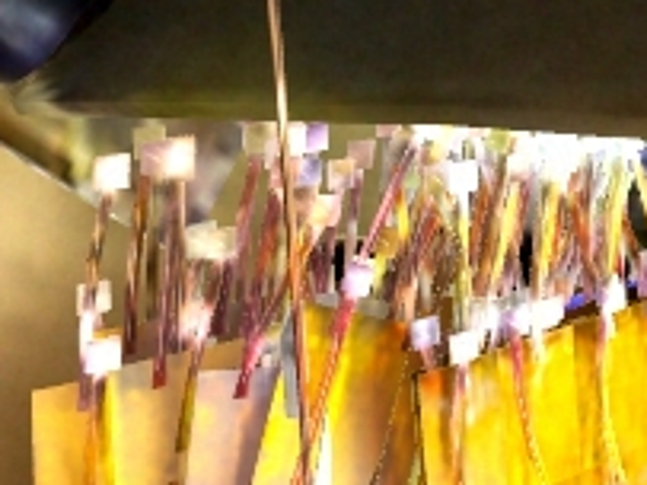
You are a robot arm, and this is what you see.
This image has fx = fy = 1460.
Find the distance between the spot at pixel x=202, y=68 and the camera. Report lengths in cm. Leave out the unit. 26.4
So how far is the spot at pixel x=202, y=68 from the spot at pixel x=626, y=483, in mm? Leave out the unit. 154
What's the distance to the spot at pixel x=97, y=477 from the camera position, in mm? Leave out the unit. 292
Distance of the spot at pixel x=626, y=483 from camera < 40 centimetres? yes
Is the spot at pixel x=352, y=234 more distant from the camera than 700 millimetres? no
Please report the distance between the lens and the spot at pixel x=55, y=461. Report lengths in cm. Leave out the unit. 28.5
